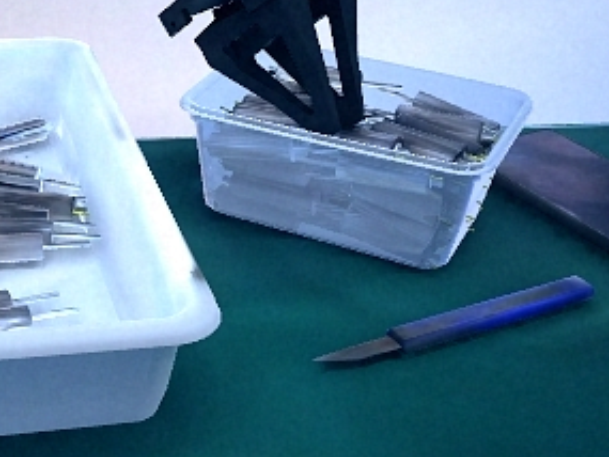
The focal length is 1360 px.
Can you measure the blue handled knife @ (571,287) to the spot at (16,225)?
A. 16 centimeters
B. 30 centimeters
B. 30 centimeters
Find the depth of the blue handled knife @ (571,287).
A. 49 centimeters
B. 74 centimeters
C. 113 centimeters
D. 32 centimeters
B. 74 centimeters
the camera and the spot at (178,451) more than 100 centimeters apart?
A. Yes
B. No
B. No
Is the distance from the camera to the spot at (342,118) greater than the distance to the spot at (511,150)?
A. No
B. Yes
A. No
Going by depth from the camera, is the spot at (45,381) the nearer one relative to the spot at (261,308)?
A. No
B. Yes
B. Yes
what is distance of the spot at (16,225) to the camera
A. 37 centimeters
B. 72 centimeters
B. 72 centimeters
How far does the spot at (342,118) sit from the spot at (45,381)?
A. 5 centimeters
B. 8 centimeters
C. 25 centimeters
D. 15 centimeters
C. 25 centimeters
